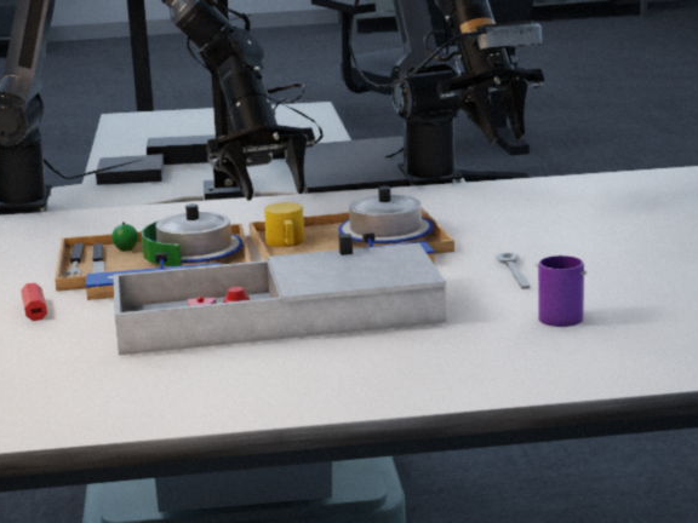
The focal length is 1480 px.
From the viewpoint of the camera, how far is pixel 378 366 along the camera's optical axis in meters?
1.523

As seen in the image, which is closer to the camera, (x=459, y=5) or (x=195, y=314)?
(x=195, y=314)

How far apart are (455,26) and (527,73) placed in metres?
0.115

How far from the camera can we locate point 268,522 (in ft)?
8.411

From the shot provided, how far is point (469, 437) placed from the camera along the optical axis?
4.831 ft

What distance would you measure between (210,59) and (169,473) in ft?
2.504

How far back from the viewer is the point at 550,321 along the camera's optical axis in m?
1.606

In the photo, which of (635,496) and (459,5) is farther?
(635,496)

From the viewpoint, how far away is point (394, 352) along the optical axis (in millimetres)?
1556

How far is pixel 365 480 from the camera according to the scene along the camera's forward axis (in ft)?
8.680

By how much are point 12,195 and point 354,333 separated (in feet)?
2.336

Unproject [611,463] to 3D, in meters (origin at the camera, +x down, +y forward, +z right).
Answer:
(0.403, 2.938, 0.524)

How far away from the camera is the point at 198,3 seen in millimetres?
2008

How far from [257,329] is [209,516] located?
3.357ft

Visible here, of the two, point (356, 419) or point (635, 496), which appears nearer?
point (356, 419)

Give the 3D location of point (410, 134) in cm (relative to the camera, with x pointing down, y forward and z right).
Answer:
(-18.6, 216.2, 9.0)

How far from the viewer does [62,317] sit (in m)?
1.703
